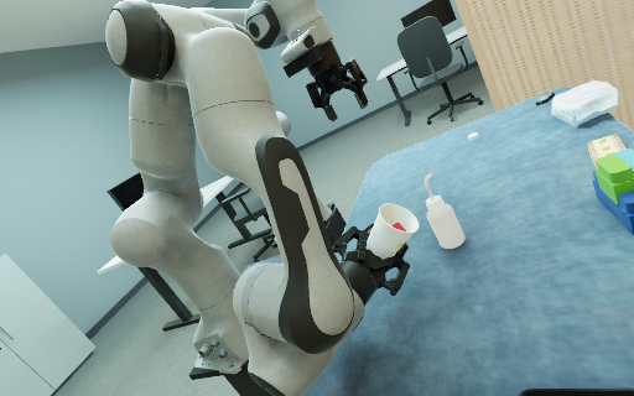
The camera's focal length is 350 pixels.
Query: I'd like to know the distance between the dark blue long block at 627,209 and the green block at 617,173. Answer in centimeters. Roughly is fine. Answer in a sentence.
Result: distance from the dark blue long block at 627,209 to the green block at 617,173 is roughly 5 cm
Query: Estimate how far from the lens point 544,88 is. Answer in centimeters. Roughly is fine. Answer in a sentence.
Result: Relative to the camera, point 544,88 sits at a depth of 131 cm.
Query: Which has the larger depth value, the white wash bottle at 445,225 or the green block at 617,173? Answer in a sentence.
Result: Of the white wash bottle at 445,225 and the green block at 617,173, the more remote from the camera is the white wash bottle.
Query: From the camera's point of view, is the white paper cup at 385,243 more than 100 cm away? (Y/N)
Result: N
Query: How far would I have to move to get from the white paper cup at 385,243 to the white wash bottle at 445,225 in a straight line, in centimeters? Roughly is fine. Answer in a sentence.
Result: The direct distance between the white paper cup at 385,243 and the white wash bottle at 445,225 works out to 17 cm.
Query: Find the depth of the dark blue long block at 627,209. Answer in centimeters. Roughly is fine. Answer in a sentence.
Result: From where the picture was taken, the dark blue long block at 627,209 is about 52 cm away.
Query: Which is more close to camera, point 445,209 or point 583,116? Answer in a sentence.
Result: Comparing point 445,209 with point 583,116, the nearer to the camera is point 445,209.
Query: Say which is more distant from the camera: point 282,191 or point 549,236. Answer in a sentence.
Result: When point 282,191 and point 549,236 are compared by camera distance, the farther is point 549,236.
